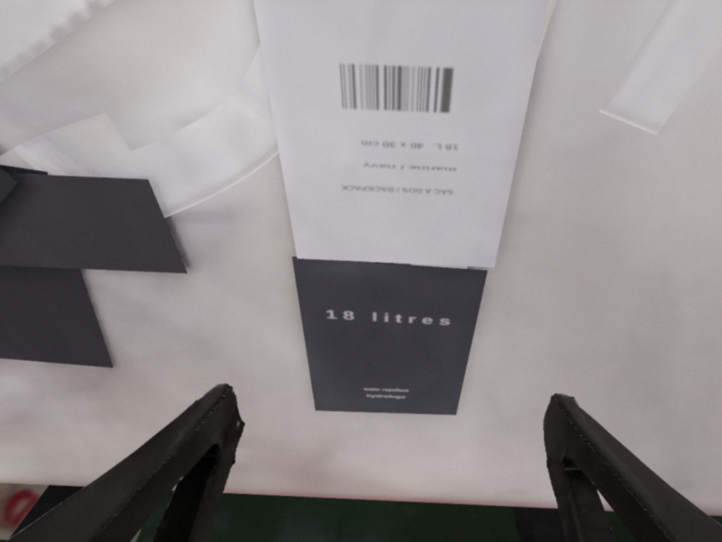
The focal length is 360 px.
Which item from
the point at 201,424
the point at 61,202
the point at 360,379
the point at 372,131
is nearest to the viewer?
the point at 201,424

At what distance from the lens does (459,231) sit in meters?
0.127

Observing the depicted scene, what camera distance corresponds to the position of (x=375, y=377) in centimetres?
17.5

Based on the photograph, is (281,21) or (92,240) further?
(92,240)

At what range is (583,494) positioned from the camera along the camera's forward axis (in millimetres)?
81

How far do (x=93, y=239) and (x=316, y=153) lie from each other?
0.301 ft

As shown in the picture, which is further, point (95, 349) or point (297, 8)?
point (95, 349)

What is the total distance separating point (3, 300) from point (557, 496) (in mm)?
219

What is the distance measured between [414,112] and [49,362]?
0.675 ft

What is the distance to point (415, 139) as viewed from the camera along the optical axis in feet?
0.362

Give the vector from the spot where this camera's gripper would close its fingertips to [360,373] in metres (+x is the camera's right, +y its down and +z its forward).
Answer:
(-0.008, 0.013, 0.075)

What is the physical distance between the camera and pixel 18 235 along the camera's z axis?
0.143m

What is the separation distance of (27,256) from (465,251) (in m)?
0.166

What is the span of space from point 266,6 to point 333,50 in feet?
0.063

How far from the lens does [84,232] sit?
140 mm

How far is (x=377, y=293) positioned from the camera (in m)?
0.146

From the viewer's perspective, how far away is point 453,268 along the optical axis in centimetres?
13.7

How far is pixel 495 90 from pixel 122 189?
0.124 meters

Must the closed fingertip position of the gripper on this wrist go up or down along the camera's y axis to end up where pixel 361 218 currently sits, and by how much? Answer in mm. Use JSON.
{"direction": "up", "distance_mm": 55}

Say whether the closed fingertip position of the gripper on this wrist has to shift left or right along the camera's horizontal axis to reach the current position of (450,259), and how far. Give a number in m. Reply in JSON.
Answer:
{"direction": "right", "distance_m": 0.025}

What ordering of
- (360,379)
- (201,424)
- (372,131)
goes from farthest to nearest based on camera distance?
1. (360,379)
2. (372,131)
3. (201,424)

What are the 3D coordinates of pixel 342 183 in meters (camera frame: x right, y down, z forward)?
(-0.006, -0.029, 0.120)

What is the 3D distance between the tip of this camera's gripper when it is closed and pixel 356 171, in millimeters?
71

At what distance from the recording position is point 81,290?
0.159 m

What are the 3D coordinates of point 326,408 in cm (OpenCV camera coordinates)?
(-1.7, 7.2, 19.2)

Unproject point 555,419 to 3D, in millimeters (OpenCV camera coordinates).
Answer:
(49, 37, 89)

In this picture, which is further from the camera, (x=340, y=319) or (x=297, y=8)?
(x=340, y=319)
